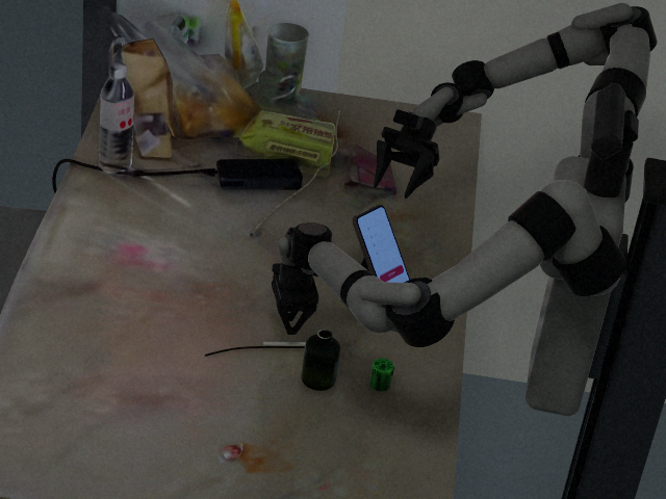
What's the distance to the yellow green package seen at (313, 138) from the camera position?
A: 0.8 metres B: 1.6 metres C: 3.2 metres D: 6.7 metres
C
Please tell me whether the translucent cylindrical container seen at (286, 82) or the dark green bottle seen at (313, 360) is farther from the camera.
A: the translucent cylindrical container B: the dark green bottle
A
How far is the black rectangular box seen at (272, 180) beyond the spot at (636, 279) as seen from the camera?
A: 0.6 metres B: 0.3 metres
A
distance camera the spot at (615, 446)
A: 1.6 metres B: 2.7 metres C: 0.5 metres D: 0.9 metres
B
